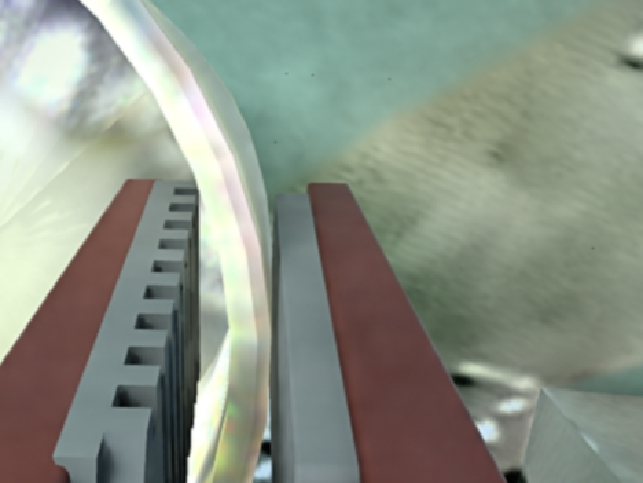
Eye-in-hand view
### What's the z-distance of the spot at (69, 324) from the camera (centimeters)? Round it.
Approximately 5 cm.

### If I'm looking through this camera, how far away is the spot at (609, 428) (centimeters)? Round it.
About 15 cm.

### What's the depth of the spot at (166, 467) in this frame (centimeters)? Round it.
Somewhere near 5 cm.

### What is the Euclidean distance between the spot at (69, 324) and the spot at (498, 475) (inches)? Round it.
Best guess: 1 in.

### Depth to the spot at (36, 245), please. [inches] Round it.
Looks like 4 in.

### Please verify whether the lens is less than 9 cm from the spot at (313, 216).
Yes

